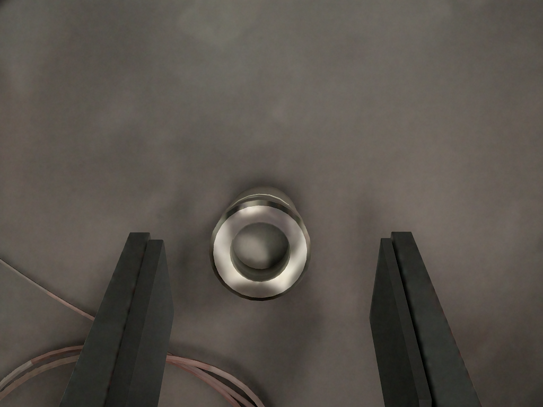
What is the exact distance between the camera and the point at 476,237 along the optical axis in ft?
0.550

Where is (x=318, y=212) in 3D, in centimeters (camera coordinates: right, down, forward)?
(1.4, 0.3, 16.6)

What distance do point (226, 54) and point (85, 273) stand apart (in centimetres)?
7.4

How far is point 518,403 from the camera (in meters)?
0.173

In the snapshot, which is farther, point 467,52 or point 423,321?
point 467,52

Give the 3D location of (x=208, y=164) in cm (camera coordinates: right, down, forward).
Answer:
(-1.8, -1.1, 16.4)

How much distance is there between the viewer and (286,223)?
4.78 inches

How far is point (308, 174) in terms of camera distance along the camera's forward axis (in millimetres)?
165

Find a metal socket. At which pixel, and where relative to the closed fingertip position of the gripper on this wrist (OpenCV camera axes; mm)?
(259, 219), offset (-2, -13, -6)

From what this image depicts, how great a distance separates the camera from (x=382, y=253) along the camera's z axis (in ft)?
0.385

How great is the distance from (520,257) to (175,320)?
10.2 cm

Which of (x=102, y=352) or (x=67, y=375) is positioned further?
(x=67, y=375)

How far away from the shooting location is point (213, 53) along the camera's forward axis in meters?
0.161

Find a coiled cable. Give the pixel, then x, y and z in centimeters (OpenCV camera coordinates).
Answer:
(228,391), at (-1.3, 5.5, 17.0)

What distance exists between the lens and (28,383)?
6.73 inches

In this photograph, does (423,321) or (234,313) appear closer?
(423,321)

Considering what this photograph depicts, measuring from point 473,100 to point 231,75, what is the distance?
68 mm

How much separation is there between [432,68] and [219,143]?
0.063m

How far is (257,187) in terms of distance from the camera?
0.159m
